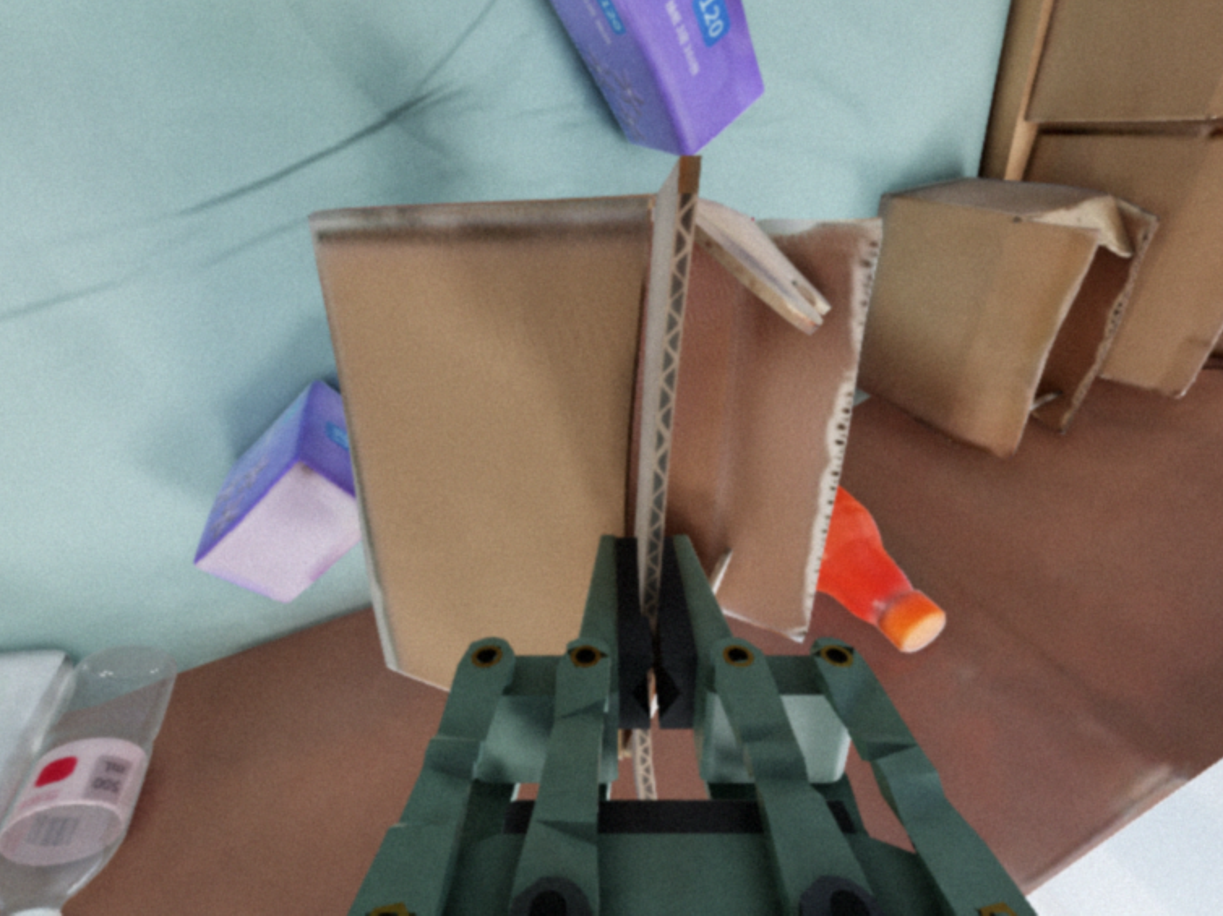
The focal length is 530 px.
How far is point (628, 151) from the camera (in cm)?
42.8
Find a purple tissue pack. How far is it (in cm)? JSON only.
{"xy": [310, 521], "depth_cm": 34.8}
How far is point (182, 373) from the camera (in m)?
0.391
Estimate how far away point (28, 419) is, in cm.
37.1
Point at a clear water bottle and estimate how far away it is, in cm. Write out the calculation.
Position in the image: (78, 785)
Endpoints: (32, 759), (134, 808)
Apparent size = √((134 - 32)² + (808 - 759)²) = 113 px
Real size ≈ 8.2 cm
Distance = focal length × real size / apparent size = 530 × 8.2 / 113 = 38.5 cm
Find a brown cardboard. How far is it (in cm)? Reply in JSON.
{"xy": [1006, 119], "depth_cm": 52.3}
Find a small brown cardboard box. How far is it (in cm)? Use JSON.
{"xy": [951, 294], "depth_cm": 49.9}
